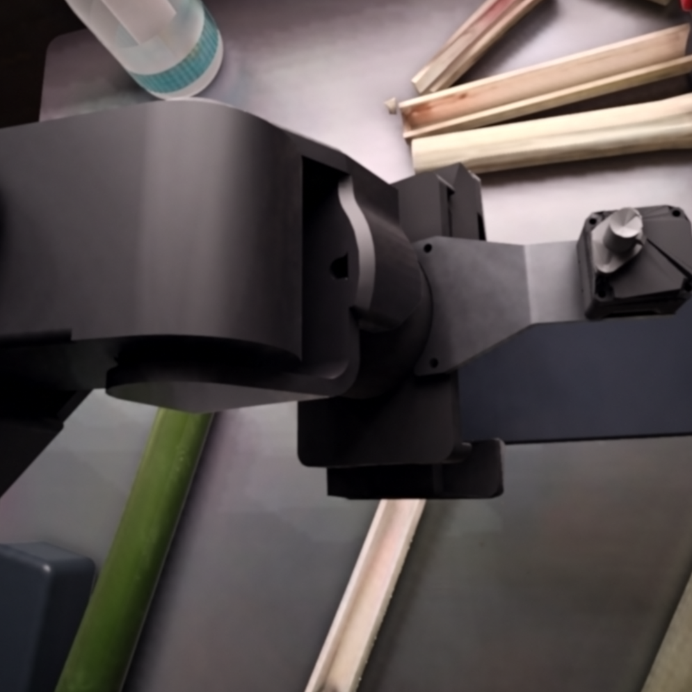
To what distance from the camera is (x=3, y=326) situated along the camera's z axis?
0.14 metres

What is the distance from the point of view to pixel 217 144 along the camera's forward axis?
0.15 metres

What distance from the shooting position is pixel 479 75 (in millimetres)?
487

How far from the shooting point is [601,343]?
0.959ft

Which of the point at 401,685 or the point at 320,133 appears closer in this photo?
the point at 401,685

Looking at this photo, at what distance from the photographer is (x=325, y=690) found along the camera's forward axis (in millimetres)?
414

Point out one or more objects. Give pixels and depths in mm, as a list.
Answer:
- clear water bottle [153, 50]: 492 mm
- green bamboo tube [116, 593]: 423 mm
- pale bamboo stick [545, 145]: 432 mm
- split bamboo trough [486, 102]: 469 mm

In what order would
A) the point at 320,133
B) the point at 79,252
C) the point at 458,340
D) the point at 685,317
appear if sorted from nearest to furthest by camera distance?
the point at 79,252
the point at 458,340
the point at 685,317
the point at 320,133

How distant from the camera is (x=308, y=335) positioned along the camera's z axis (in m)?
0.18

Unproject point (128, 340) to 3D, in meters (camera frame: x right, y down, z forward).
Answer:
(-0.048, -0.001, 0.140)

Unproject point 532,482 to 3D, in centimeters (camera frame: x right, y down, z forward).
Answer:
(11.9, 8.7, 41.3)

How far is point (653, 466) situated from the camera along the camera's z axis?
396 millimetres

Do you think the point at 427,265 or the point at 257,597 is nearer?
the point at 427,265

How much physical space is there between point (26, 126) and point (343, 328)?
0.312 ft

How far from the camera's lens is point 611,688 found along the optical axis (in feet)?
1.24

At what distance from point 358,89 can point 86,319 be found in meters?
0.43

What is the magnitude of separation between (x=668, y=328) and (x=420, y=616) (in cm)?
24.0

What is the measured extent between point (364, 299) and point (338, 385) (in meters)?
0.03
